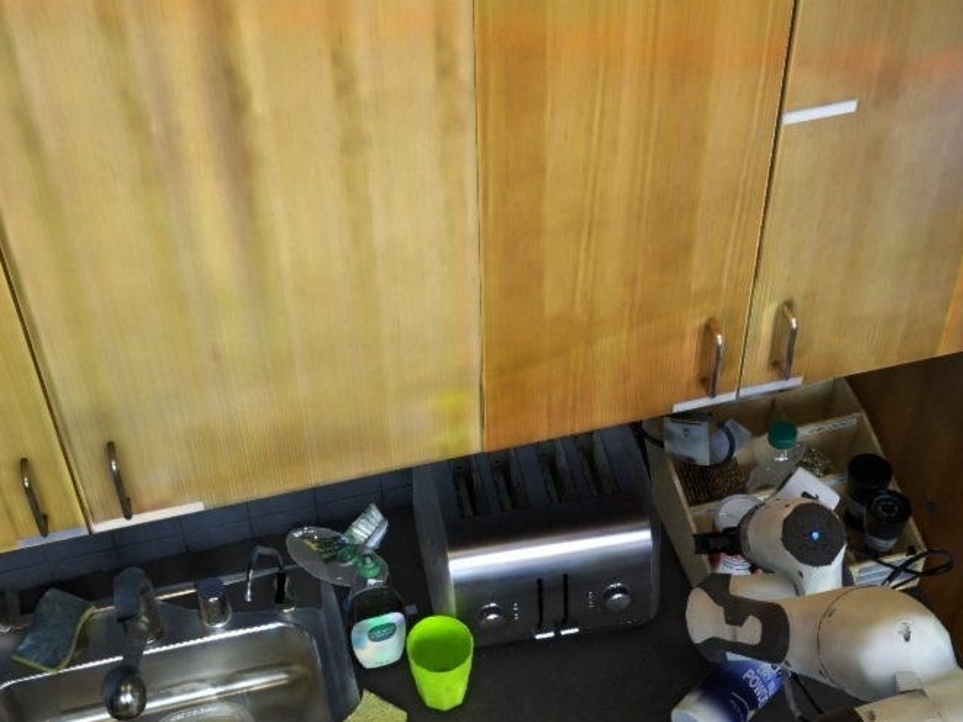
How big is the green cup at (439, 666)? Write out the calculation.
Real size ≈ 12.8 cm
Edges: (439, 615), (439, 708)
Size in pixels = 708 - 615 = 93 px
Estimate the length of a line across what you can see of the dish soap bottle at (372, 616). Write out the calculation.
Real size ≈ 8.4 cm
Edges: (344, 616), (407, 616)
Size in pixels = 407 - 344 = 63 px
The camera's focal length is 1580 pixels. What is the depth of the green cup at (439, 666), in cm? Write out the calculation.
Distance = focal length · real size / size in pixels = 1580 · 12.8 / 93 = 217.5 cm
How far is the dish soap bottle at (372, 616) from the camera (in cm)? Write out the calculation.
Distance = focal length · real size / size in pixels = 1580 · 8.4 / 63 = 210.7 cm
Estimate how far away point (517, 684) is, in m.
2.130
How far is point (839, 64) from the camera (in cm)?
151.6
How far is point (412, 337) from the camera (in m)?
1.658
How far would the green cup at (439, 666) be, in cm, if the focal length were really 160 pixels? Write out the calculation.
Distance = focal length · real size / size in pixels = 160 · 12.8 / 93 = 22.0 cm
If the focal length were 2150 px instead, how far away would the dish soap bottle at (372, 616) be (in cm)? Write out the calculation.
Distance = focal length · real size / size in pixels = 2150 · 8.4 / 63 = 286.7 cm
